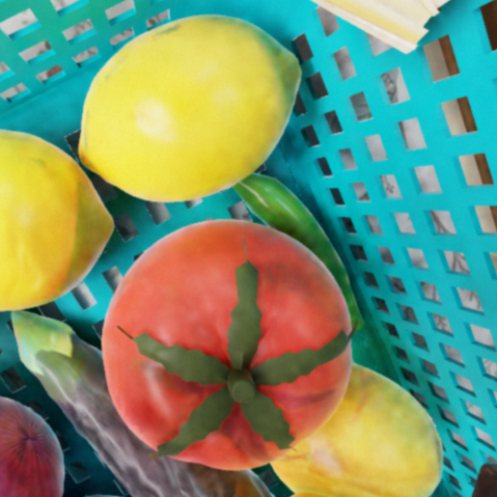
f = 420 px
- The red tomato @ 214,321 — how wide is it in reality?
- Approximately 6.8 centimetres.
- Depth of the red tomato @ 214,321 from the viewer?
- Approximately 10.1 centimetres.
